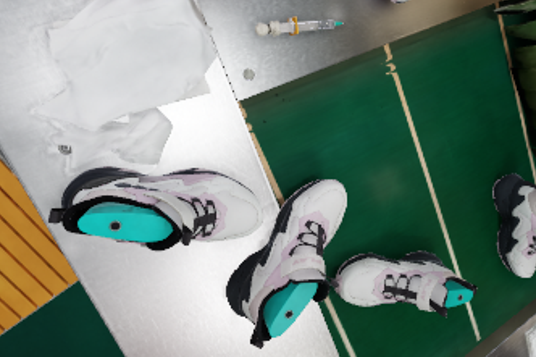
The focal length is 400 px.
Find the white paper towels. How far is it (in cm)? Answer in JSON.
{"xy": [108, 63], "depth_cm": 51.6}
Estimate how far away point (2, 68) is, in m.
0.488
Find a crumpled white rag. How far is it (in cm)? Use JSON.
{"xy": [152, 133], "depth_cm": 54.5}
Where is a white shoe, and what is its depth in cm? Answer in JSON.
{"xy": [383, 281], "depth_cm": 75.1}
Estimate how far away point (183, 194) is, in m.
0.524
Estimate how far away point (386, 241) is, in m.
0.832
